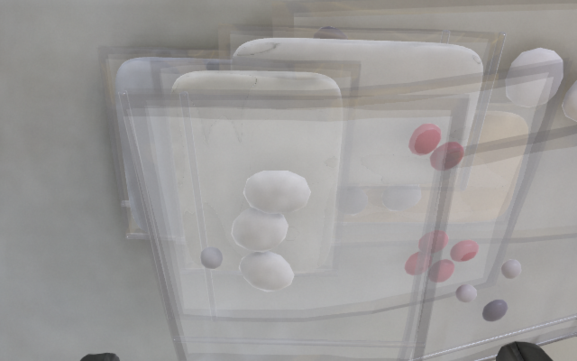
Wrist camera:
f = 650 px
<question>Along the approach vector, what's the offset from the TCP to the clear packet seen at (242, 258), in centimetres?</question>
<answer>0.6 centimetres</answer>
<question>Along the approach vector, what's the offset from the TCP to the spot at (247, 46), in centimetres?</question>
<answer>2.1 centimetres</answer>
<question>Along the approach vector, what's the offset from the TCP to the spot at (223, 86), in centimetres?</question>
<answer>1.4 centimetres</answer>
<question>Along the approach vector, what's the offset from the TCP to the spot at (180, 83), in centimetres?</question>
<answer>1.4 centimetres</answer>
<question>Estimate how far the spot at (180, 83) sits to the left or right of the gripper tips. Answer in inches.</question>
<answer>left: 0.7 inches</answer>
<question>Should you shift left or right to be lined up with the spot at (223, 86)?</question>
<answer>left</answer>
